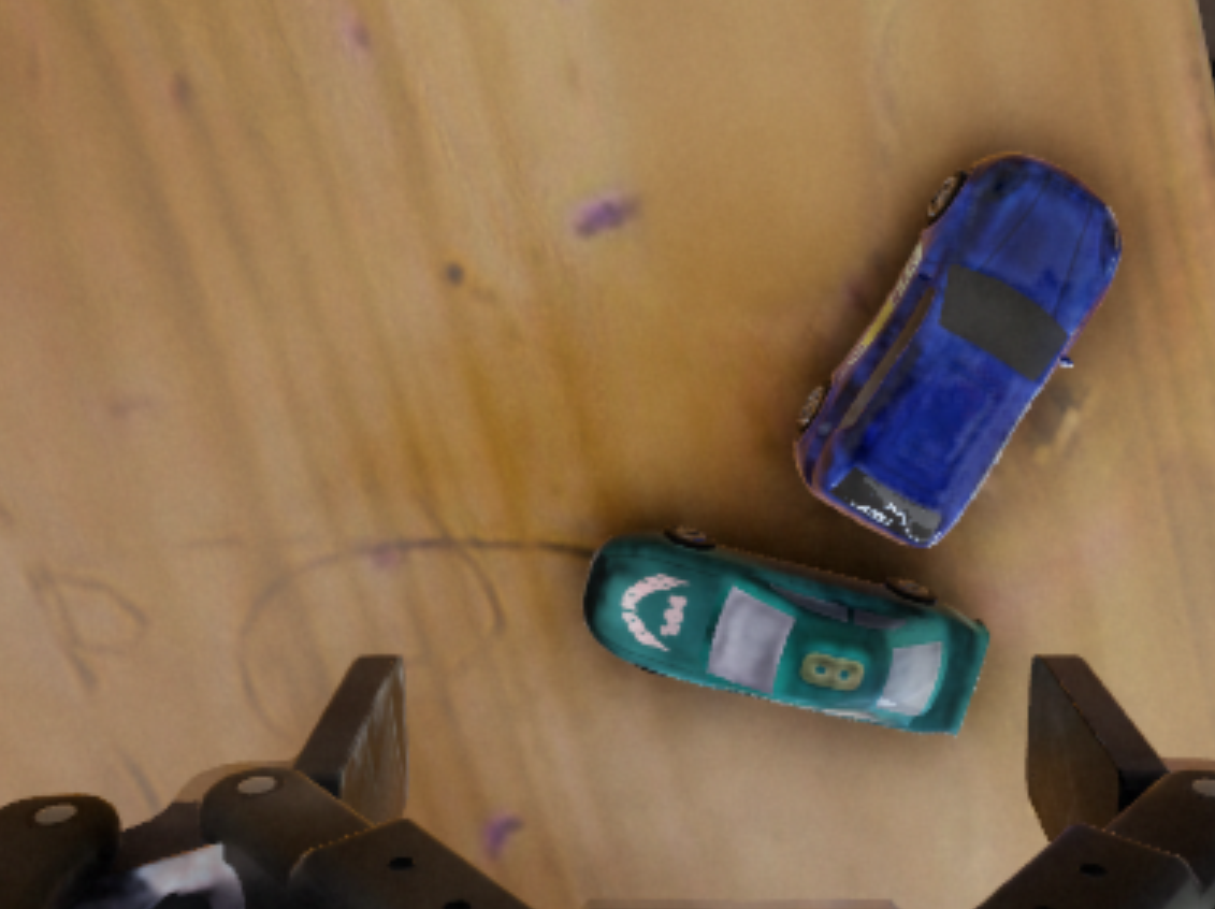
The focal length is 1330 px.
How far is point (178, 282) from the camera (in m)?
0.226
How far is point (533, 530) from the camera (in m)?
0.238
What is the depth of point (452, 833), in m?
0.250
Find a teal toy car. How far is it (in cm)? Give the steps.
Location: (646, 607)
Edges: (586, 580), (979, 675)
Size in the image = sqrt((979 - 586)^2 + (675 - 580)^2) = 404 px
True size: about 7.1 cm
Distance from the camera = focal length * true size / size in the image = 1330 * 7.1 / 404 = 23.4 cm
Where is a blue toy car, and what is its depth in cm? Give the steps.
Location: (949, 323)
Edges: (855, 518), (1070, 174)
Size in the image = sqrt((1070 - 855)^2 + (518 - 174)^2) = 406 px
True size: about 6.6 cm
Distance from the camera = focal length * true size / size in the image = 1330 * 6.6 / 406 = 21.6 cm
